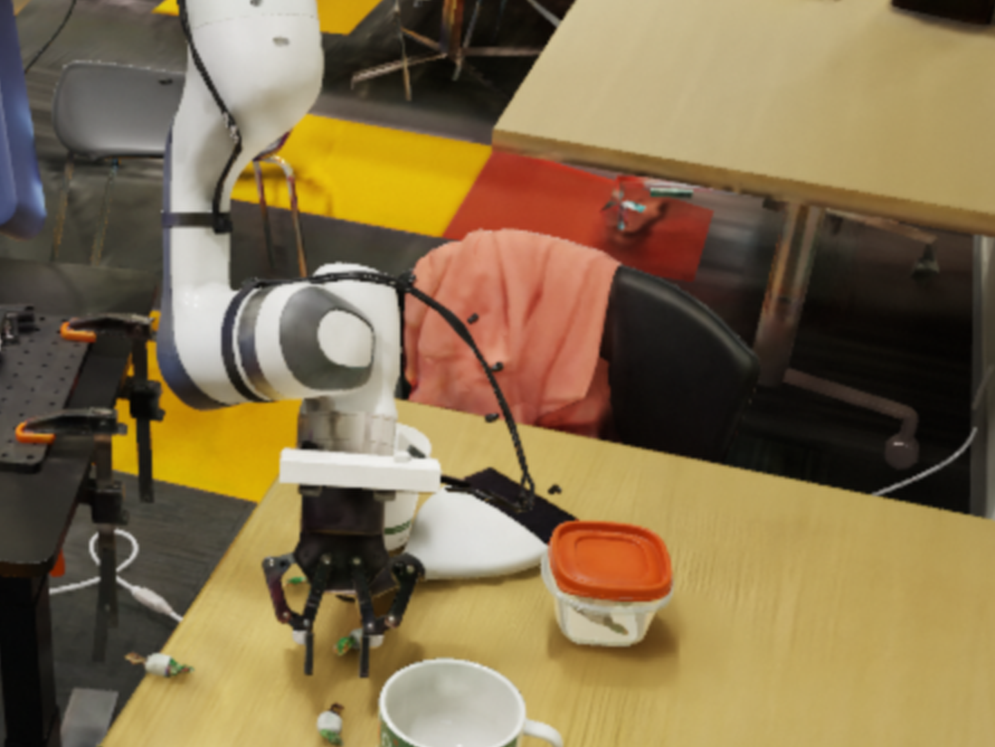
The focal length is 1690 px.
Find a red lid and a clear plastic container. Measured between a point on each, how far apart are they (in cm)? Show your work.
Red lid: pixel (616, 573), depth ≈ 156.6 cm
Clear plastic container: pixel (598, 622), depth ≈ 156.6 cm
Offset across the image ≈ 4.9 cm
Depth offset = 156.6 − 156.6 = 0.0 cm
Total distance = √(offset across the image² + depth offset²) = √(4.9² + 0.0²) = 4.9 cm
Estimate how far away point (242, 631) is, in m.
1.591
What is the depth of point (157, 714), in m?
1.488
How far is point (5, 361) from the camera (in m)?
1.843
